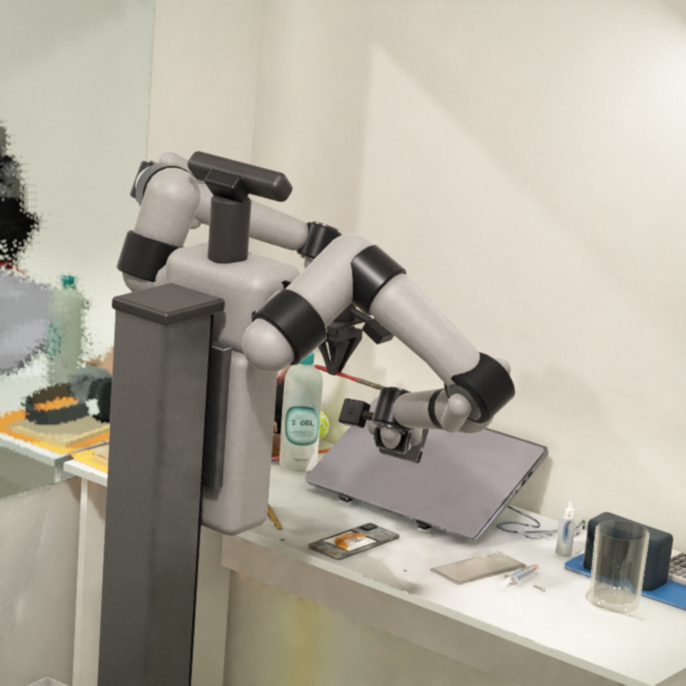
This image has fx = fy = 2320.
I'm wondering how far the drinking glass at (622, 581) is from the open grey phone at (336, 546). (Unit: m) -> 0.48 m.
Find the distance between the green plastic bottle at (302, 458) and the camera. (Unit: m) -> 4.09 m.
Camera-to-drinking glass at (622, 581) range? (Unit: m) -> 3.60 m.
